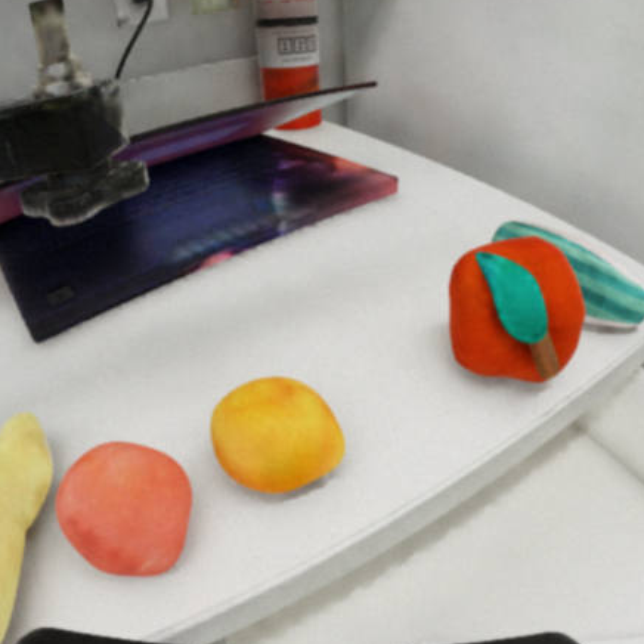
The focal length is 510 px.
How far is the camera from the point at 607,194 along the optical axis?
45.8 cm

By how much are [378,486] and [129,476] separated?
0.109 meters

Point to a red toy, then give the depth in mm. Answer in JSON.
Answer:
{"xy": [132, 531], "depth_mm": 163}

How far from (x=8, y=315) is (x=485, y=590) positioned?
41.2 cm

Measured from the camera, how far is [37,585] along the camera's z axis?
0.173 metres

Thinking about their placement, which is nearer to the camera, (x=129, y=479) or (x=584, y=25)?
(x=129, y=479)

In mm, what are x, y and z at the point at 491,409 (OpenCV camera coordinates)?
(89, 45, 256)

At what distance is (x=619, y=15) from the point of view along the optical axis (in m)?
0.363

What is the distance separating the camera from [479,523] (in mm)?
372

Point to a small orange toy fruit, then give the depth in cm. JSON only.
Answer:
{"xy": [307, 442], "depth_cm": 20.1}

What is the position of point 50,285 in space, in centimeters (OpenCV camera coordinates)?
(-19.6, -2.9, 33.6)

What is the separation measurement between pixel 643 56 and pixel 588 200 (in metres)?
0.165

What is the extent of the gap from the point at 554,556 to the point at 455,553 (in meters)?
0.081

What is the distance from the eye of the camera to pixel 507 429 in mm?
245

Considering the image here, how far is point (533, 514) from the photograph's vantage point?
14.74 inches

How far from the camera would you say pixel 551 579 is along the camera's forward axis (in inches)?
12.84

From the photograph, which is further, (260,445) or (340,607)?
(340,607)

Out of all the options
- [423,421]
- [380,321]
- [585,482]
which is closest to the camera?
[423,421]

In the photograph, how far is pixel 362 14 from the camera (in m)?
0.655
